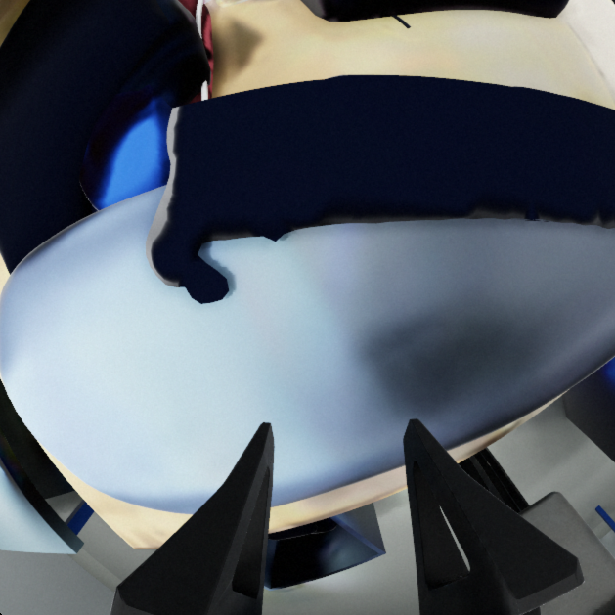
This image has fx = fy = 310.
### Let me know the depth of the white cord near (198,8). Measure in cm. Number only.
19.7

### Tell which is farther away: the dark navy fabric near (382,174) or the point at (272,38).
point at (272,38)

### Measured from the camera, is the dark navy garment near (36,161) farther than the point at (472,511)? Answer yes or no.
yes

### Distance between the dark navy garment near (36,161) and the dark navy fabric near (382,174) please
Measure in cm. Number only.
30.9

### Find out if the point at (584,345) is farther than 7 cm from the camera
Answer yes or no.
yes

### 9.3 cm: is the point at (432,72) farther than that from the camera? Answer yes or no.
yes

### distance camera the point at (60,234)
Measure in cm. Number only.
18.1

